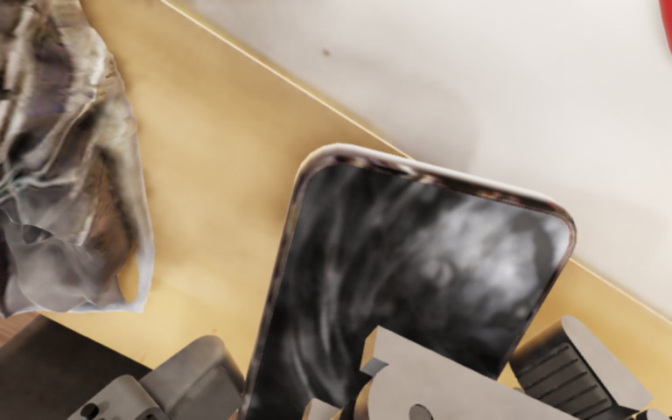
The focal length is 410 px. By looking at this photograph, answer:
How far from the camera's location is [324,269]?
0.367ft

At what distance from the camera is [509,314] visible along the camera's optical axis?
0.394 feet

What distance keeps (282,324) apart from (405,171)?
5.7 cm

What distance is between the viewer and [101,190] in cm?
14.0

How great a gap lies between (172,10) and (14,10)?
0.137 feet

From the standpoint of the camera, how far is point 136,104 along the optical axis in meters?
0.141

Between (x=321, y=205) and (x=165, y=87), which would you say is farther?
(x=165, y=87)

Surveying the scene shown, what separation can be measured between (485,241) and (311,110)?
0.225 feet

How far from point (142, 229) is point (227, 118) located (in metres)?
0.056

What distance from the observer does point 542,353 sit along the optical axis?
0.121 m

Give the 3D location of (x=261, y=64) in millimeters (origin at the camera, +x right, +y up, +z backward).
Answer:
(-24, 47, -132)

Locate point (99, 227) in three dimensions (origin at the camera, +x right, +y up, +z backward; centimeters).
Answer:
(-8.0, -0.6, -14.0)

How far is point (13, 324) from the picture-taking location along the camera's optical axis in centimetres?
152.6

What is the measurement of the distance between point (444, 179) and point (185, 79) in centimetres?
9.1

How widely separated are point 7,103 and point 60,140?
0.68 inches

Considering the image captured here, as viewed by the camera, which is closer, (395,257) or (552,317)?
(395,257)

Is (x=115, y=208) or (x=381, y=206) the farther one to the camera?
(x=115, y=208)

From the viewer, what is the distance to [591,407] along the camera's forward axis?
109mm

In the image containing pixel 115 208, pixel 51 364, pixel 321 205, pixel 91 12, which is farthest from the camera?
pixel 51 364

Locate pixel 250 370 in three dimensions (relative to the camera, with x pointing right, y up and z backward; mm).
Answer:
(-26, -50, -127)

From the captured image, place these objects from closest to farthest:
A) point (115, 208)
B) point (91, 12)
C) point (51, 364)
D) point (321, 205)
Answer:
point (321, 205)
point (91, 12)
point (115, 208)
point (51, 364)

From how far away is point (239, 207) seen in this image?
153 mm

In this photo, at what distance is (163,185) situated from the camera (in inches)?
6.00
